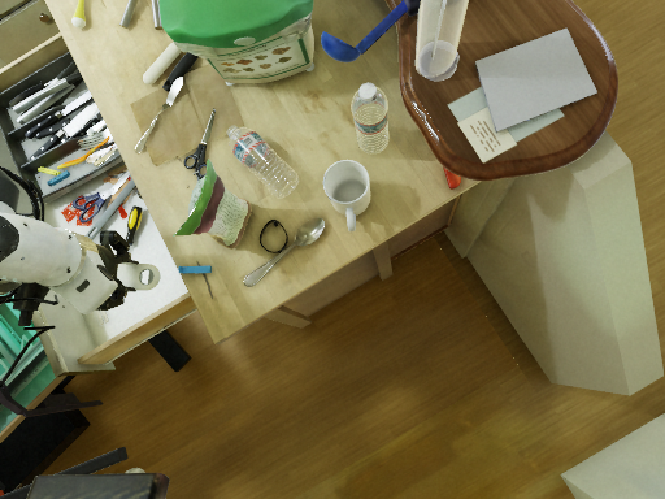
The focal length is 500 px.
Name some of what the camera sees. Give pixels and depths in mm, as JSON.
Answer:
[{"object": "brown paper", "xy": [208, 90], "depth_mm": 1067}, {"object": "white mug", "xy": [355, 183], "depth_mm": 974}, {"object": "papers", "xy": [555, 79], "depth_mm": 808}]

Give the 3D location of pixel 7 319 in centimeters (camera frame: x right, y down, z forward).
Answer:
(-76.8, 16.4, 118.9)

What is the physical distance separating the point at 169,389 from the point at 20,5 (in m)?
1.42

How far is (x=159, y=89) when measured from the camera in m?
1.09

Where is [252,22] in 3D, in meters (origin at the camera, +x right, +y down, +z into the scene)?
(-0.133, -0.378, 0.841)

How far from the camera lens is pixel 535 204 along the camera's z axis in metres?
1.02

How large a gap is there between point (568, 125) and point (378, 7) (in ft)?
1.62

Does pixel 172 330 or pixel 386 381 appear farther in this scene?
pixel 172 330

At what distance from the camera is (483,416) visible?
1.70 metres

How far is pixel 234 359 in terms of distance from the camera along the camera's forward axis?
6.076 ft

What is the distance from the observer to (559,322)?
1.28 m

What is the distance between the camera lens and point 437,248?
6.037 ft

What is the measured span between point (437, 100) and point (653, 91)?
148.0cm

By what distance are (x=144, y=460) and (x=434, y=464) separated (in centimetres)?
102.8

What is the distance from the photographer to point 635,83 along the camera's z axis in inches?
73.72

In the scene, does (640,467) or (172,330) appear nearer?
(640,467)

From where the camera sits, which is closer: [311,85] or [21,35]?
[311,85]

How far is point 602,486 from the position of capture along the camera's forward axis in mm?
1391
